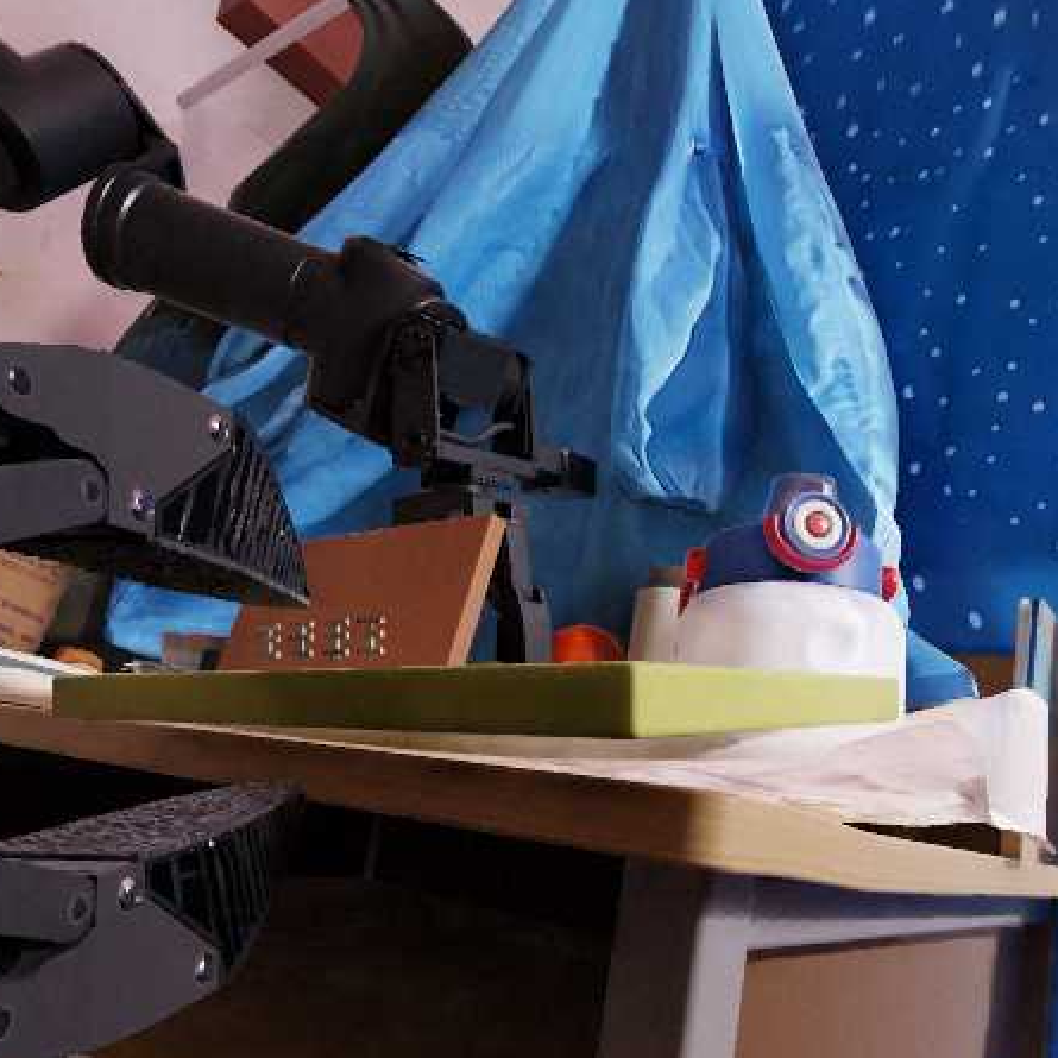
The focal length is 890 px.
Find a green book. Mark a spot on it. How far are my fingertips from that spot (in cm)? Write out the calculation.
Where the fingertips would meet: pixel (288, 694), depth ≈ 19.6 cm
Green book: pixel (374, 700), depth ≈ 17.2 cm
Forward = object depth - fingertip depth = 17.2 - 19.6 = -2.4 cm
Right of the fingertips ≈ 2.6 cm
Down from the fingertips ≈ 0.0 cm
Straight-line distance = √(forward² + right² + down²) = √((-2.4)² + 2.6² + 0.0²) = 3.5 cm
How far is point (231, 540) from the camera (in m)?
0.15
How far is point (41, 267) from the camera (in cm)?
129.4
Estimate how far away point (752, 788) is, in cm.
31.2
